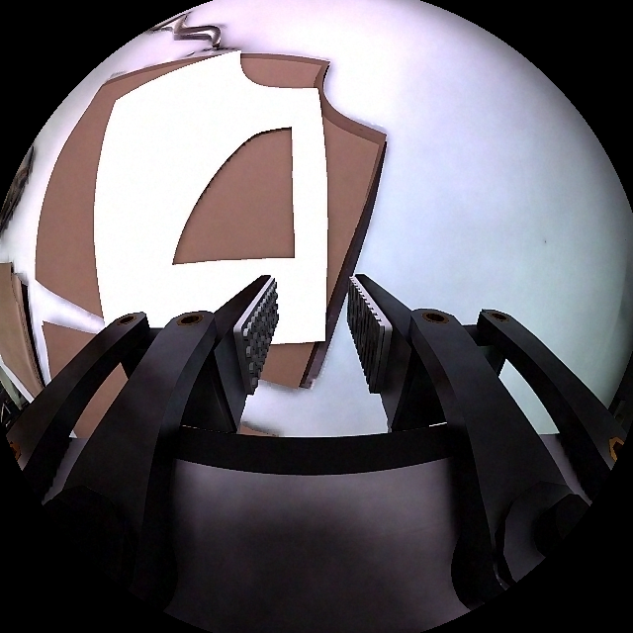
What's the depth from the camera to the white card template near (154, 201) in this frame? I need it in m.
Close to 0.185 meters.
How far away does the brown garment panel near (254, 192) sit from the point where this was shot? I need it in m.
It's about 0.193 meters away.
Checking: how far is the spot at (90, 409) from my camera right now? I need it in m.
About 0.266 meters.
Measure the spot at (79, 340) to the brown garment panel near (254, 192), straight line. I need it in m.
About 0.355 meters, straight-line.
